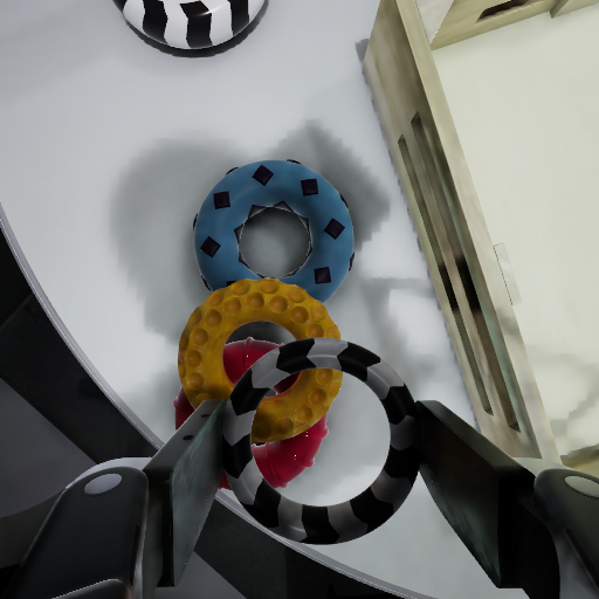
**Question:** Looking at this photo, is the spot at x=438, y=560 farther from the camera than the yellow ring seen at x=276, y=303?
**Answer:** Yes

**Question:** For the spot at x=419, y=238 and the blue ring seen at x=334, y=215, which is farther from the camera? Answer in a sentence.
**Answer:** Seen from the camera, of the spot at x=419, y=238 and the blue ring seen at x=334, y=215 the further one is the spot at x=419, y=238.

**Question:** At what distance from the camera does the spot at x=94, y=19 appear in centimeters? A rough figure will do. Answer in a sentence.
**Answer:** The spot at x=94, y=19 appears at a camera distance of 18 centimetres.

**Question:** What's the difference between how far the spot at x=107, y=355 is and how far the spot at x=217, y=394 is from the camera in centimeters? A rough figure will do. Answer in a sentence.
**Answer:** Seen from the camera, the spot at x=107, y=355 lies further off than the spot at x=217, y=394 by about 5 centimetres.

